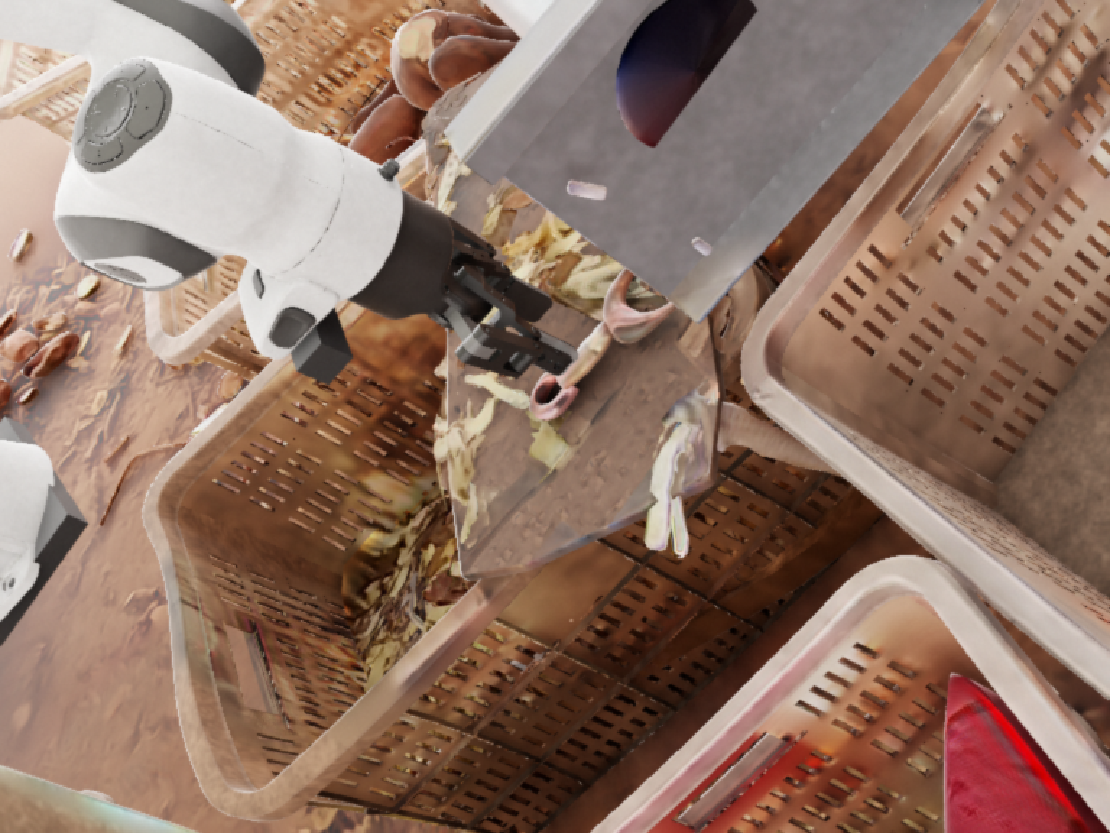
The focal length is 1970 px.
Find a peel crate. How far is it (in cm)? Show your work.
Pixel: (203, 668)
Edge pixels: (263, 369), (634, 748)
Apparent size = sqrt((634 - 263)^2 + (748 - 369)^2) = 530 px
True size ≈ 42.2 cm
Distance = focal length * true size / apparent size = 1970 * 42.2 / 530 = 156.9 cm
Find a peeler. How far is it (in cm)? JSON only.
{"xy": [613, 324], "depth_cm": 129.2}
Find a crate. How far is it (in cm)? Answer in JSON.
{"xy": [930, 638], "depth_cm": 116.1}
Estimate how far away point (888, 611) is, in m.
1.12
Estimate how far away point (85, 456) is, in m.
2.23
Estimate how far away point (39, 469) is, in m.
1.57
